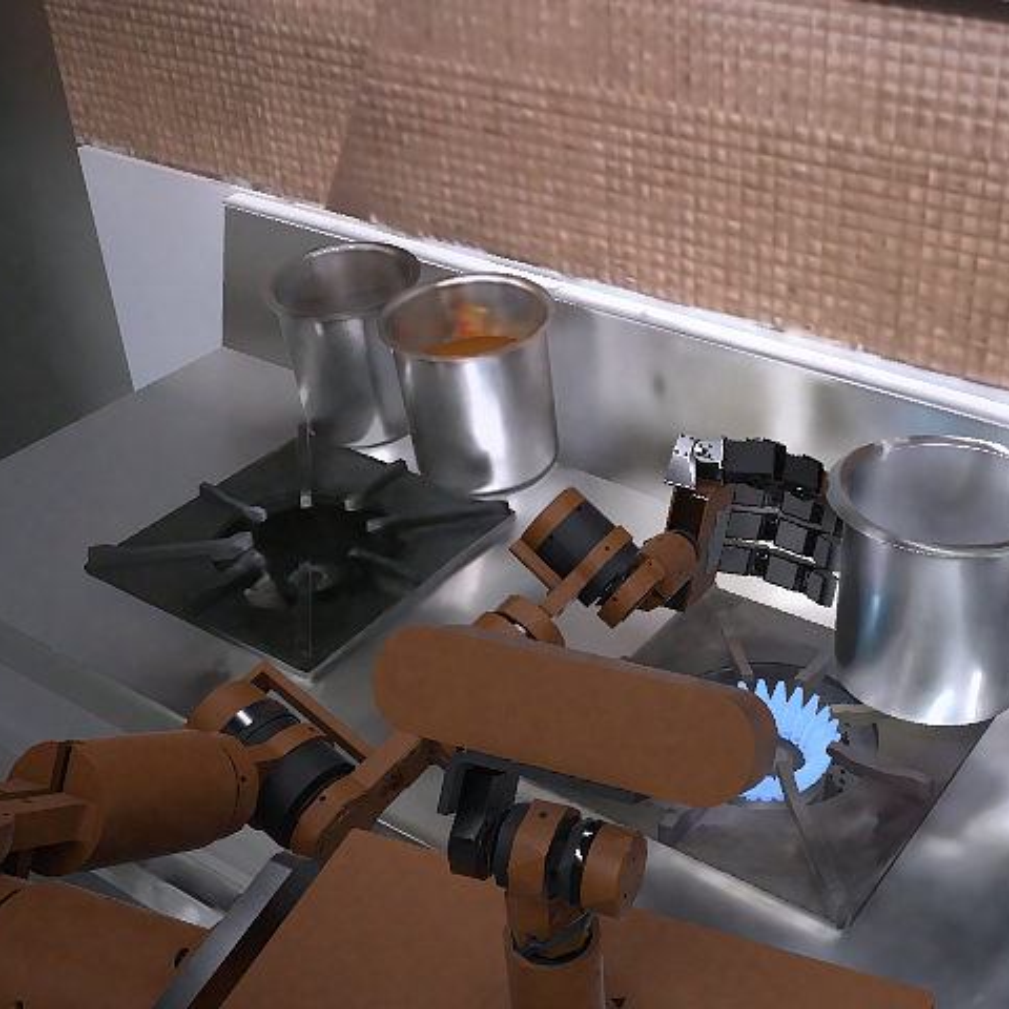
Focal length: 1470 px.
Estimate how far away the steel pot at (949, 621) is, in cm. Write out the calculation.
Physical size ≈ 27.8 cm
Edge pixels: (951, 435), (951, 725)
Apparent size = 725 − 435 = 290 px
Distance from the camera = focal length × physical size / apparent size = 1470 × 27.8 / 290 = 140.9 cm
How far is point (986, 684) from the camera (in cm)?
137.2
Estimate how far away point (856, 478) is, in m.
1.409
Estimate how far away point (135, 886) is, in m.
1.758
